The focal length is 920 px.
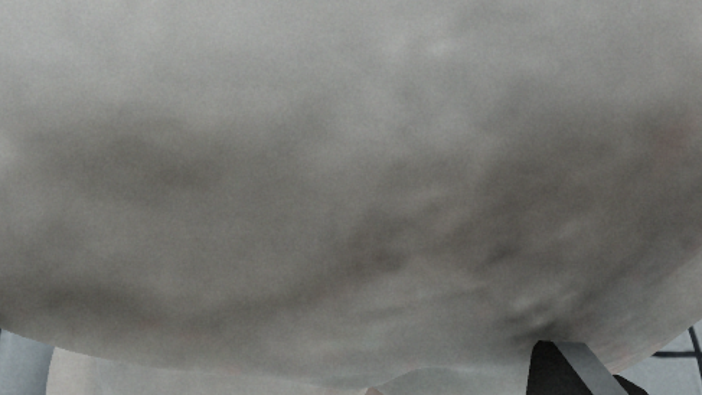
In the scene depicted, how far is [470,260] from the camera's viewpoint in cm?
12.0

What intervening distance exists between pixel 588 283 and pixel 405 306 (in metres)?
0.027

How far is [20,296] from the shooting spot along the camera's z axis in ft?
0.410

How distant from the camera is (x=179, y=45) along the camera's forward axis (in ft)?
0.307

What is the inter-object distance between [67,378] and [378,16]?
0.241 meters

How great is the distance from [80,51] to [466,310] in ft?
0.217

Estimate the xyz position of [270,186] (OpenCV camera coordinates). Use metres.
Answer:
(-0.009, -0.001, 0.105)

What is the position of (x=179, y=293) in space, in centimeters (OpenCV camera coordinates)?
(-2.3, 1.3, 12.1)

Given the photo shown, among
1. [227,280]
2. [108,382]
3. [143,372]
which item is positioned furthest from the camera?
[108,382]

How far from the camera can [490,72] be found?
98mm

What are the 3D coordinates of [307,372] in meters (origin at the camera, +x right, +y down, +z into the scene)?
(-0.007, 0.027, 0.144)

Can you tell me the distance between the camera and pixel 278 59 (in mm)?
95

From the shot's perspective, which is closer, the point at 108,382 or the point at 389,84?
the point at 389,84

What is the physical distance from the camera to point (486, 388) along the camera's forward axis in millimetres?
182

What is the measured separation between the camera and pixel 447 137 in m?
0.101

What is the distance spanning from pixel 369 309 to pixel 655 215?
0.128 feet

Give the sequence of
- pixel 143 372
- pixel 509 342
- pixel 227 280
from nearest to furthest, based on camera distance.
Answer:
pixel 227 280, pixel 509 342, pixel 143 372

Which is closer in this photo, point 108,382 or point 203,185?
point 203,185

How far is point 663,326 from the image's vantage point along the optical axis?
0.162 metres

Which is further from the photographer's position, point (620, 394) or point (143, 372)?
point (143, 372)

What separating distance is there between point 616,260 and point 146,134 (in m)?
0.068

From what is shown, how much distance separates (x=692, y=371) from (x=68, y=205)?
30.3 cm

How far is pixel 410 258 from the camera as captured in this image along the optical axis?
0.380 ft
